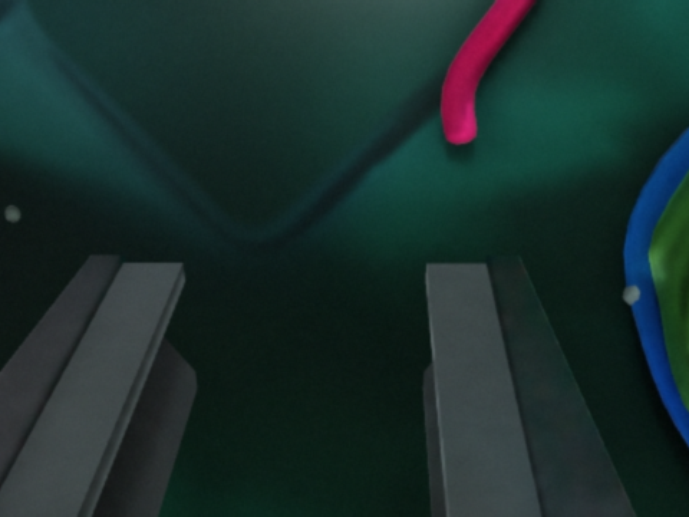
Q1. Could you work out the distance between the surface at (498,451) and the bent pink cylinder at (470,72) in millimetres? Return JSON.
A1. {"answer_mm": 131}

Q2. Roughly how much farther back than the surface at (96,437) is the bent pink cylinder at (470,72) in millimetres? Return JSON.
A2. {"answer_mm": 113}

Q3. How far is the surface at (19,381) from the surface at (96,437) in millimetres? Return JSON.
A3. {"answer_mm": 12}

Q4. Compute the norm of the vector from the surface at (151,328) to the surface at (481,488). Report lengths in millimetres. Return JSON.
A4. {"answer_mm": 43}

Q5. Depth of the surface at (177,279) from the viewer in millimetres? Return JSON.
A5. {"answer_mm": 112}

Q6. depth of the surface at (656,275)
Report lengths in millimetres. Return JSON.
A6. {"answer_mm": 199}

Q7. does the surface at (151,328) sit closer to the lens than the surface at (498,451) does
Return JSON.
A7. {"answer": false}

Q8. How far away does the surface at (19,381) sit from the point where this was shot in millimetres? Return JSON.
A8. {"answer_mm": 91}

